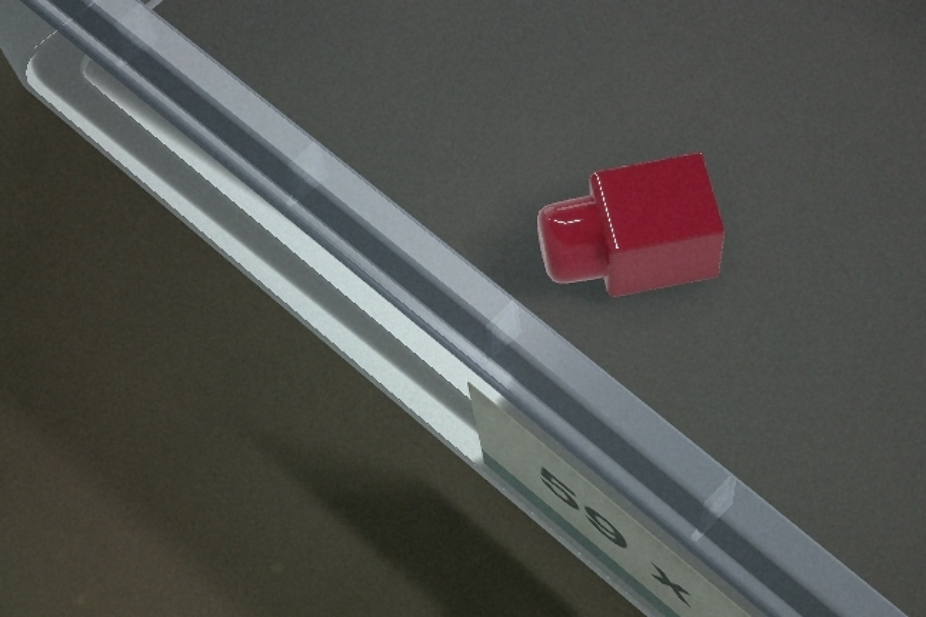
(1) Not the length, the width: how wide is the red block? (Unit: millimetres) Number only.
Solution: 59
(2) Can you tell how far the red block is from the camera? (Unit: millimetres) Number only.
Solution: 601
